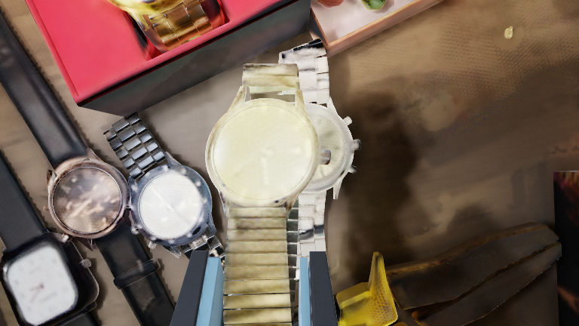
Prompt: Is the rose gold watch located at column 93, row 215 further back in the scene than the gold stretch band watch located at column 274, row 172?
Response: Yes

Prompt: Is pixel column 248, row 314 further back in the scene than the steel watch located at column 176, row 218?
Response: No

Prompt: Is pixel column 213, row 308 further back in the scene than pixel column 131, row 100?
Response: No

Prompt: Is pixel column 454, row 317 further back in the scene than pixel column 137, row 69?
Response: Yes

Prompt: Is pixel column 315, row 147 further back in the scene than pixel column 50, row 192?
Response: No

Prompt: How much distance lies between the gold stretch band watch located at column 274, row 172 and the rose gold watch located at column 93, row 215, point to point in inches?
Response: 4.8 inches

